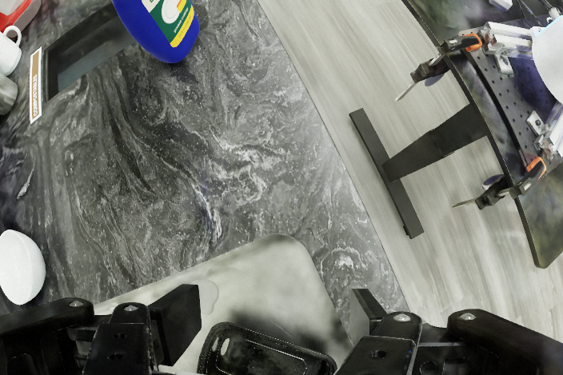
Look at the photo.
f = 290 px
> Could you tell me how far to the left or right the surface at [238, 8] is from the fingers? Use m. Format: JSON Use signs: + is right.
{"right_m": -0.08}
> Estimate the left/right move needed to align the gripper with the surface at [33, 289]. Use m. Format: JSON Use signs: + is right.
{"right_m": -0.38}
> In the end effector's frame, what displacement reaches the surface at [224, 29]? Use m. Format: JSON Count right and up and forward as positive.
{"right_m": -0.10, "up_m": 0.31, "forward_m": 0.24}
